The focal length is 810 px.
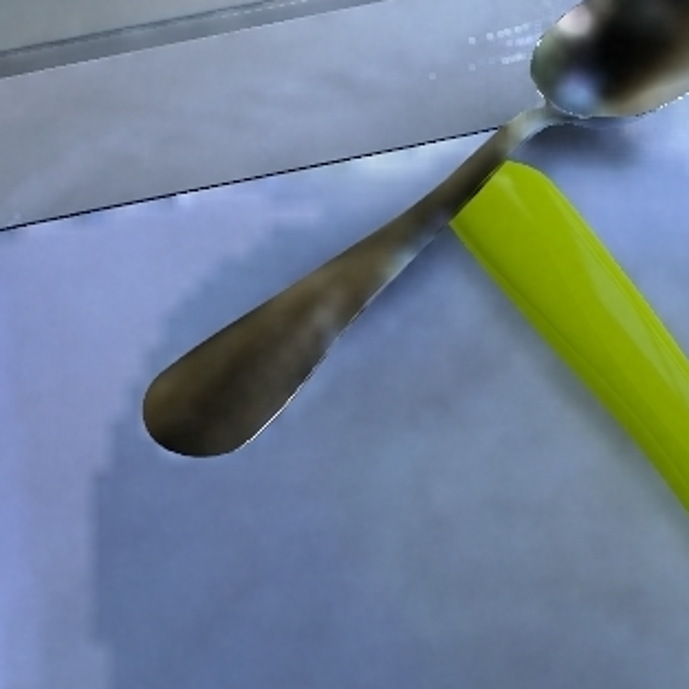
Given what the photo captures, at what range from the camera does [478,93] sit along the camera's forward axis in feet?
0.642

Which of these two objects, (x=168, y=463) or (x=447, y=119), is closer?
(x=168, y=463)

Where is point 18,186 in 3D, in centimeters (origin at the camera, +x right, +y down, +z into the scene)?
(-6.4, -3.1, 16.6)

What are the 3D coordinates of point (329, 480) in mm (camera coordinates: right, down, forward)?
(-2, 18, 107)

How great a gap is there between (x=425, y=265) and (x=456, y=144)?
0.130 feet

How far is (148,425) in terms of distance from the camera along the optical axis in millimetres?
114

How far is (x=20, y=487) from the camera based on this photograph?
0.351 ft

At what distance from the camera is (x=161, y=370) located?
12.1 cm

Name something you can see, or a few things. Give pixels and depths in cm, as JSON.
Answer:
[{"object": "metal spoon", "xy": [654, 31], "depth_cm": 17.8}]

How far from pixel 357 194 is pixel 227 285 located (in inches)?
1.32

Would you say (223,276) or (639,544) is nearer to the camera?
(639,544)

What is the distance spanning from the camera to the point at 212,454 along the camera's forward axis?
0.110 metres

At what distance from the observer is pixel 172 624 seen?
93 millimetres

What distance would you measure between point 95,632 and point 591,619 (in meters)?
0.056

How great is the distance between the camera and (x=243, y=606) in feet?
0.310

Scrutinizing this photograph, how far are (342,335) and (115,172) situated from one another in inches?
2.98

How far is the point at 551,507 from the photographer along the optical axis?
0.103 meters

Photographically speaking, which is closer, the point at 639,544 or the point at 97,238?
the point at 639,544
